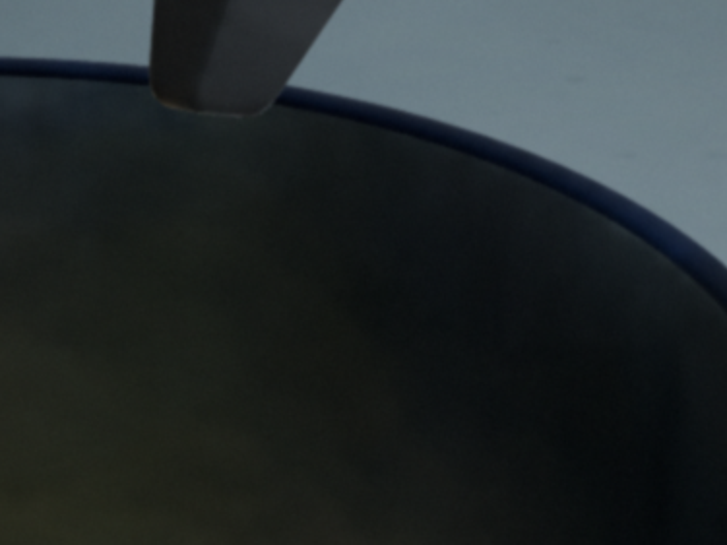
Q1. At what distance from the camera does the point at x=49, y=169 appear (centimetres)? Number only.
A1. 38.5

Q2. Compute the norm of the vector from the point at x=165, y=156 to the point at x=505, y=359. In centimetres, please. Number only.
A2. 4.2

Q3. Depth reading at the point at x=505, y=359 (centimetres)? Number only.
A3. 36.5

